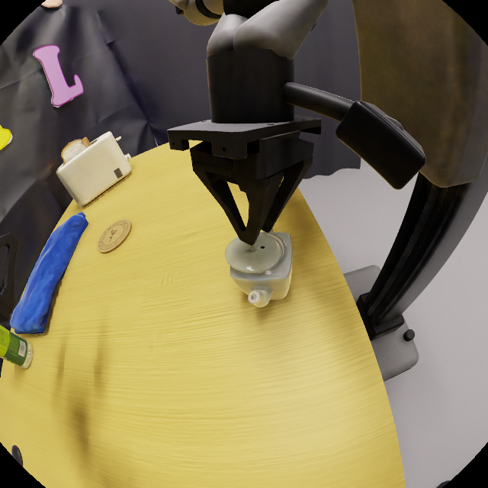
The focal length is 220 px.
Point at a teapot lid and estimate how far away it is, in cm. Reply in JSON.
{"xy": [241, 251], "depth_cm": 20.6}
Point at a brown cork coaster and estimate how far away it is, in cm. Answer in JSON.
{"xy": [107, 238], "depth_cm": 41.7}
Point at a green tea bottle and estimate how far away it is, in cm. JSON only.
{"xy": [25, 356], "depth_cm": 23.2}
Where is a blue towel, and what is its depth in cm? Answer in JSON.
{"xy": [34, 309], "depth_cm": 28.3}
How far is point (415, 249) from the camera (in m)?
0.340
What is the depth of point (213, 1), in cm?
14.1
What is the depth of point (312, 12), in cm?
7.1
